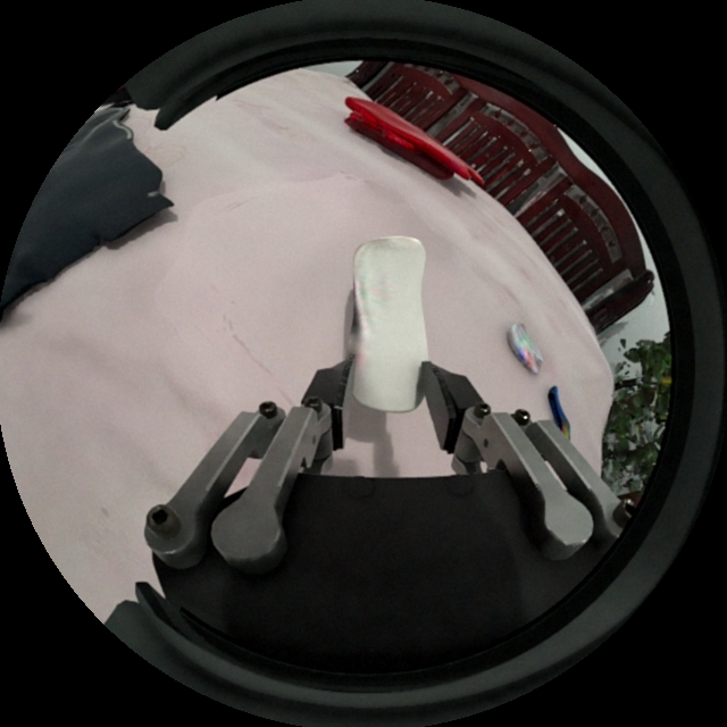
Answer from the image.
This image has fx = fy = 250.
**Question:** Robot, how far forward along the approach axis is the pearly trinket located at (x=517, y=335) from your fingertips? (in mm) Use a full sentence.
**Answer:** Along the tool axis, the pearly trinket located at (x=517, y=335) sits beyond the tool tip by 214 millimetres.

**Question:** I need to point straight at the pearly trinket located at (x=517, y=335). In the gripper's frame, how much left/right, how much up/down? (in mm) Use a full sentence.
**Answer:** The alignment correction needed for the pearly trinket located at (x=517, y=335) in the gripper's own frame is 213 millimetres right and 36 millimetres down.

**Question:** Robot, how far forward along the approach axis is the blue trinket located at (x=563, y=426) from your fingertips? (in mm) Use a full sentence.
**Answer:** Along the tool axis, the blue trinket located at (x=563, y=426) sits beyond the tool tip by 159 millimetres.

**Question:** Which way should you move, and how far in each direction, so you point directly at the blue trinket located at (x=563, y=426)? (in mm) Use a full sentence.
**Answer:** Pointing the fingers straight at the blue trinket located at (x=563, y=426) calls for a shift of 328 millimetres right and 176 millimetres down.

